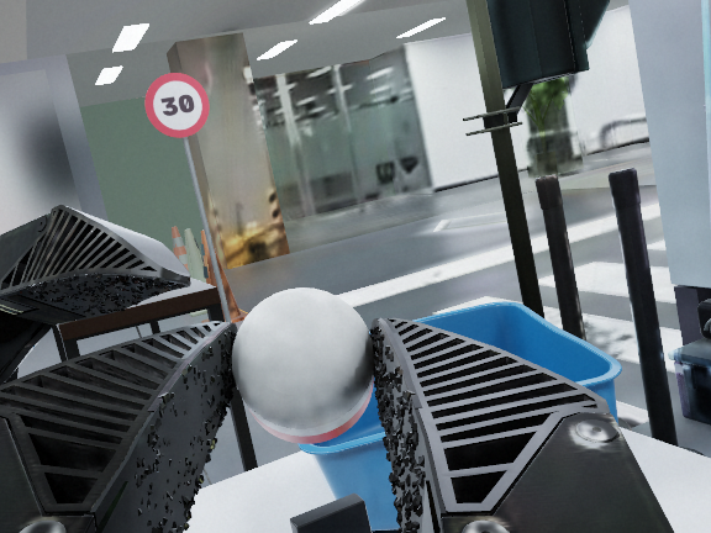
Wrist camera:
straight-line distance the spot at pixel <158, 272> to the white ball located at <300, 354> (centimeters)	8.8
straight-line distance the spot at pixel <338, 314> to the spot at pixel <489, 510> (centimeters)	6.0
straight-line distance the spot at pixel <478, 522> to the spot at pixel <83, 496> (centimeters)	4.7
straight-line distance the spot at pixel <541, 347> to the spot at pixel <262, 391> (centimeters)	62.5
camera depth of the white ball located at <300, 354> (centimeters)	13.5
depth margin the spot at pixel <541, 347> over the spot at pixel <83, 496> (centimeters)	63.7
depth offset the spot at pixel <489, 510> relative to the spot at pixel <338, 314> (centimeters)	-5.5
